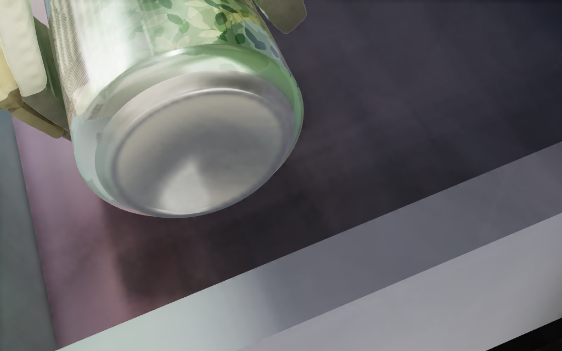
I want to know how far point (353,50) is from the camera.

about 306mm

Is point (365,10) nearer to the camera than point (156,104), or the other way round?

point (156,104)

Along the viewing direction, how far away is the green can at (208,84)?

about 161mm

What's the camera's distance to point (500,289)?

about 178mm

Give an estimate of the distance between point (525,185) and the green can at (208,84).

about 79mm

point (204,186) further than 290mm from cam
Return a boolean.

false

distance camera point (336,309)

about 141mm

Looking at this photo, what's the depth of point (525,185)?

about 150mm

